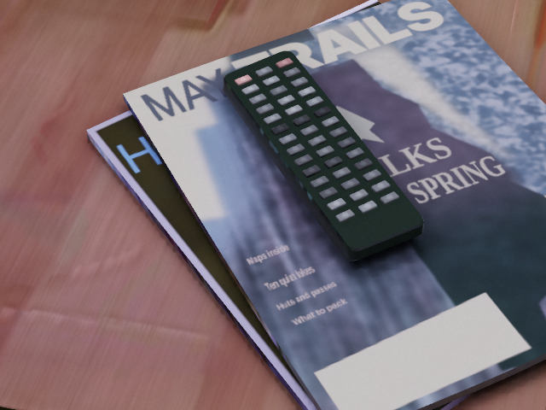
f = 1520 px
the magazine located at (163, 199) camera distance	80.7 centimeters
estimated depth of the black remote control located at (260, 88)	83.7 centimeters
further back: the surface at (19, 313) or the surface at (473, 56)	the surface at (473, 56)
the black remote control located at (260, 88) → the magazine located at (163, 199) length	8.6 centimeters
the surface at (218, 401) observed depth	71.4 centimeters
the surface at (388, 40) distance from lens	89.3 centimeters
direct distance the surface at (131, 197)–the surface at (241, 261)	8.7 centimeters
